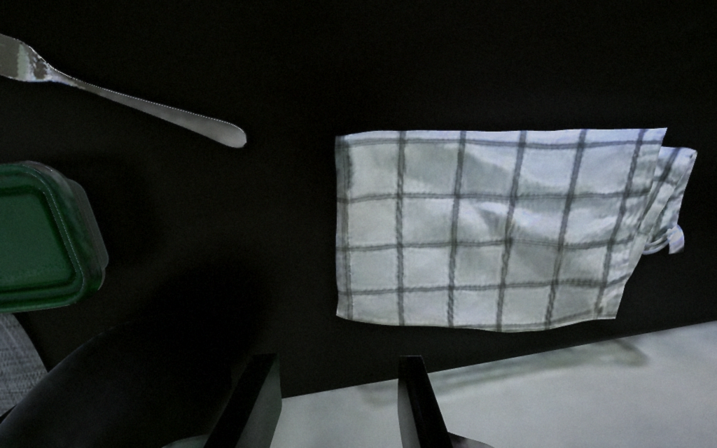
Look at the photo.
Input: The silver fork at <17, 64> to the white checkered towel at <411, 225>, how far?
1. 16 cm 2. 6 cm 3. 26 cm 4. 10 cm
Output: 3.
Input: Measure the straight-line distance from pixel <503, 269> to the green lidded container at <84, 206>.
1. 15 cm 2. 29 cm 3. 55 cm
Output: 2.
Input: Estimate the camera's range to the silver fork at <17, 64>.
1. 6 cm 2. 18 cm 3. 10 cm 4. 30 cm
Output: 2.
